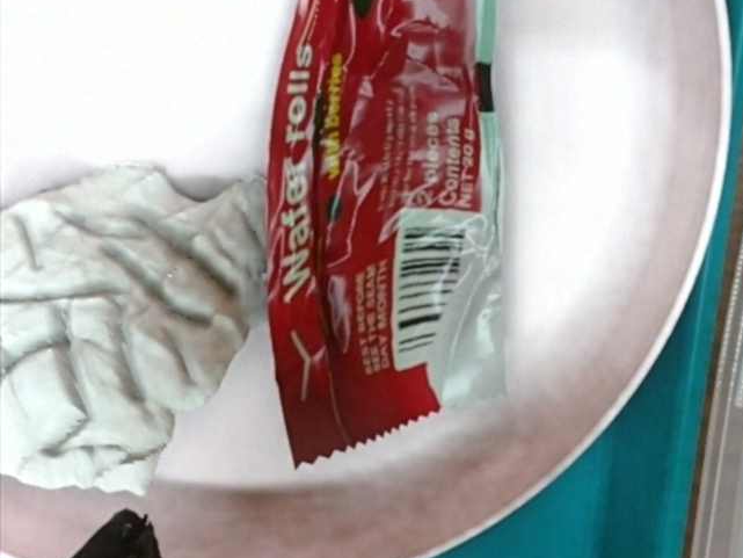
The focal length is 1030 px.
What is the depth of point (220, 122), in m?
0.199
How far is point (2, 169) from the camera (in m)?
0.197
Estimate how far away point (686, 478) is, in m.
0.211
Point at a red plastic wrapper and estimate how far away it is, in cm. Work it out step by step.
Location: (336, 230)
Opposite edges: (266, 165), (502, 163)
Span in the image = √((502 − 266)² + (165 − 163)²) = 236 px
Real span ≈ 4.3 cm
Depth = focal length × real span / span in the image = 1030 × 4.3 / 236 = 18.8 cm
